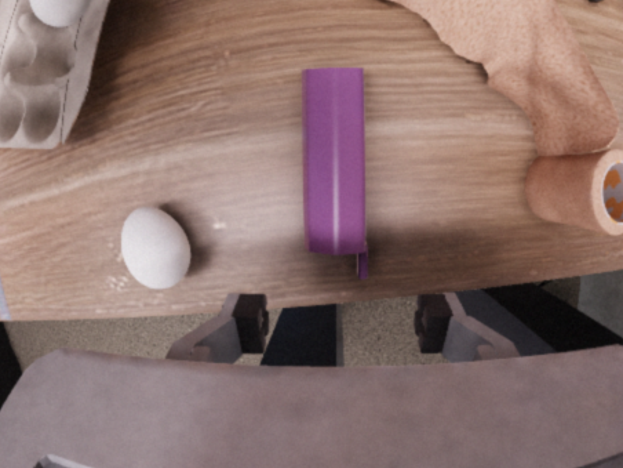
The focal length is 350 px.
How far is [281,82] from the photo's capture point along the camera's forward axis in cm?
21.5

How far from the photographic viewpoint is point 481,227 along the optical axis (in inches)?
8.64

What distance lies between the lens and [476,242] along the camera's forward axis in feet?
0.726

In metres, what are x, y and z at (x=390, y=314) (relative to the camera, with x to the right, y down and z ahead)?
(0.262, 0.264, 1.117)

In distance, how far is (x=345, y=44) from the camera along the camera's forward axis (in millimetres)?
208

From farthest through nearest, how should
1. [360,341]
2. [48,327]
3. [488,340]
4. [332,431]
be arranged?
[48,327] > [360,341] > [488,340] > [332,431]

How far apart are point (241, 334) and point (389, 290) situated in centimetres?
13.5

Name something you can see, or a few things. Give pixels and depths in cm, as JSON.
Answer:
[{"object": "grey egg carton", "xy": [24, 80], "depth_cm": 18.2}, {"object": "purple case", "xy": [345, 151], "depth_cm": 19.2}, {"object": "white egg", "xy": [153, 261], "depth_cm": 19.4}]

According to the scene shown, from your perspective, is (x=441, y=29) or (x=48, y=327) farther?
(x=48, y=327)

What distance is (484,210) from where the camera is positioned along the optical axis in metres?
0.218

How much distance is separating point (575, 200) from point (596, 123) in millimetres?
47

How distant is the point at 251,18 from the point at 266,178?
0.115 metres

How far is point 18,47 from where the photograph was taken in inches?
7.72

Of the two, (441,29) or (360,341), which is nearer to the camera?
(441,29)

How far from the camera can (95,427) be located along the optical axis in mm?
63

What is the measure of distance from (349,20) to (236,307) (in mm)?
196

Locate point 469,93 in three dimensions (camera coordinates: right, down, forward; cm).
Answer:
(10.4, -9.7, 20.7)

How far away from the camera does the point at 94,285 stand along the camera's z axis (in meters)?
0.247
